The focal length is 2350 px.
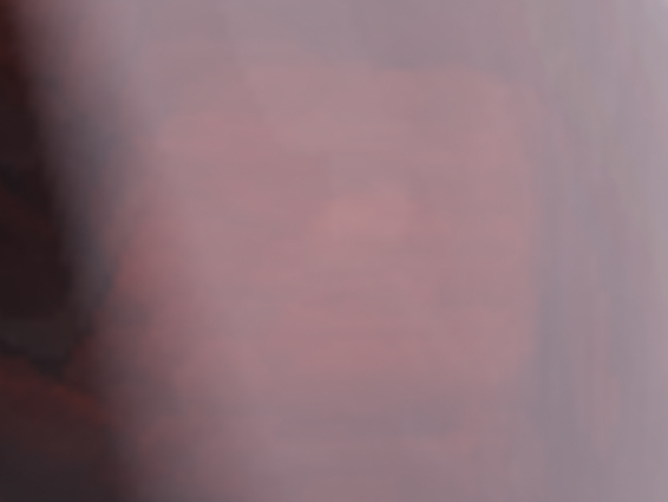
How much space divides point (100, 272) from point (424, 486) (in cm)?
14.3

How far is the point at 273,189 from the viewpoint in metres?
0.826

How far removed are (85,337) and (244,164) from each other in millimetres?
108

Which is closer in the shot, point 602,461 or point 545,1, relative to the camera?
point 545,1

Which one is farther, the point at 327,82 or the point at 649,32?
the point at 327,82

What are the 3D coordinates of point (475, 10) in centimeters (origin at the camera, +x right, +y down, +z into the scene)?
(4.6, -7.8, 76.4)

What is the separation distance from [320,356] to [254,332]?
0.026 metres

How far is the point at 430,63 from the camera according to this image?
0.781 meters

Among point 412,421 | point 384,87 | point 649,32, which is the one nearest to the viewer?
point 649,32

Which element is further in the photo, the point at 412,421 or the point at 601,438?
the point at 412,421

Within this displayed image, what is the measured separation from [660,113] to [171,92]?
189 mm

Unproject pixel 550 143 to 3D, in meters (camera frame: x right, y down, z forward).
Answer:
(0.071, -0.035, 0.771)

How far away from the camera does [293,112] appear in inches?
31.82

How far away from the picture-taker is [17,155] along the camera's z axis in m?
0.857

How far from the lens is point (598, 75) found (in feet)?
2.431

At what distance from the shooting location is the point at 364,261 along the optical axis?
0.830 metres

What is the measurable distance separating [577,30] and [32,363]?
27.6 cm

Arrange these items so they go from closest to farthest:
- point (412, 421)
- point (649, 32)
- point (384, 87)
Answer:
1. point (649, 32)
2. point (384, 87)
3. point (412, 421)

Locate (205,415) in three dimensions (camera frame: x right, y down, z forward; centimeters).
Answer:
(-4.8, 6.2, 88.5)

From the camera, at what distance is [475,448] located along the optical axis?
0.850 metres

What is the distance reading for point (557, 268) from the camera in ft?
2.597

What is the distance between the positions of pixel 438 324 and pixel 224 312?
3.21 inches

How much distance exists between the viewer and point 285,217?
0.831m
